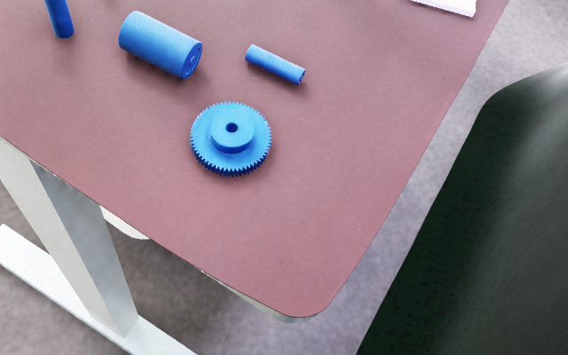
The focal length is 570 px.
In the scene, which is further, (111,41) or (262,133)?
(111,41)

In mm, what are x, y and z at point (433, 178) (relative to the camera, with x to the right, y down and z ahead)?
(383, 3, 1452)

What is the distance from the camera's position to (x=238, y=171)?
427 millimetres

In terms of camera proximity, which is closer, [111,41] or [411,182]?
[111,41]

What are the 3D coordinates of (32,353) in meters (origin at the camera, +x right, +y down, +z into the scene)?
(-0.502, 0.352, 1.131)

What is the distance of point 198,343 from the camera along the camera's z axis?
3.888 ft

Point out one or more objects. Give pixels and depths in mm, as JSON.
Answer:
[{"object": "blue large cylinder", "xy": [161, 54], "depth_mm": 439}, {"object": "blue medium cylinder", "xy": [61, 28], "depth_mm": 453}, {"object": "blue thin rod", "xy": [279, 70], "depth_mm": 466}]

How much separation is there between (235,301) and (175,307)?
0.425 ft

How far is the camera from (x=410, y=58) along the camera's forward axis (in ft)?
1.669

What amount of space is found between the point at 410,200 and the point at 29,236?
891 millimetres

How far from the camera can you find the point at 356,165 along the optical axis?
0.450 m

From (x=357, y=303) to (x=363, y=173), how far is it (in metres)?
0.881

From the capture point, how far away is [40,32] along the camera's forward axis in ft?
1.520

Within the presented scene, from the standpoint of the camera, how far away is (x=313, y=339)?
4.015 ft

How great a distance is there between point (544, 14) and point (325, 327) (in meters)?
1.242

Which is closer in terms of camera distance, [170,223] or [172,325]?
[170,223]

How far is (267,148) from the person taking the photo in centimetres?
43.3

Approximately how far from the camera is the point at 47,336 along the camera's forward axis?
1149 millimetres
